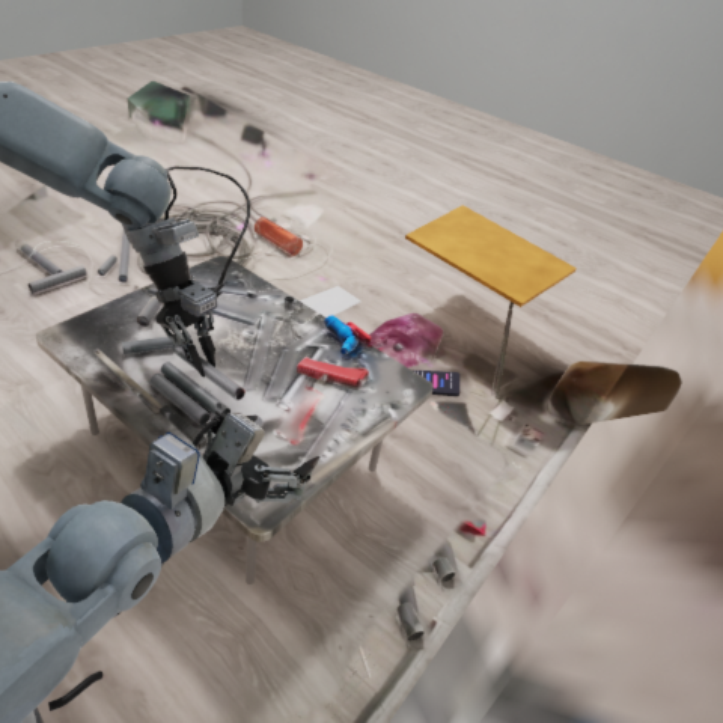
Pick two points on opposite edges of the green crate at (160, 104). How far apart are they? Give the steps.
Real span ~ 25.5 cm
Edge pixels: (128, 104), (189, 119)
Span in the image = sqrt((189 - 128)**2 + (119 - 104)**2) = 63 px
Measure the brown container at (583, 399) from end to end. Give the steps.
Real span ~ 30.3 cm
Edge pixels: (553, 393), (679, 393)
Span in the image = 679 - 553 = 126 px
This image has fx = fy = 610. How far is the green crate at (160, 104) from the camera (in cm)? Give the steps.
Depth = focal length * real span / span in the image = 610 * 25.5 / 63 = 246.9 cm
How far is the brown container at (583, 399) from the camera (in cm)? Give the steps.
Depth = focal length * real span / span in the image = 610 * 30.3 / 126 = 146.7 cm
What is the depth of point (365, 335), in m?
1.148
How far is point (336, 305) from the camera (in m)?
1.669
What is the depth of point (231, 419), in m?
0.657
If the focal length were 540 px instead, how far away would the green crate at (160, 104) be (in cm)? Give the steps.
Depth = focal length * real span / span in the image = 540 * 25.5 / 63 = 218.6 cm
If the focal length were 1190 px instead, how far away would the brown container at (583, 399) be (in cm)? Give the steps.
Depth = focal length * real span / span in the image = 1190 * 30.3 / 126 = 286.2 cm
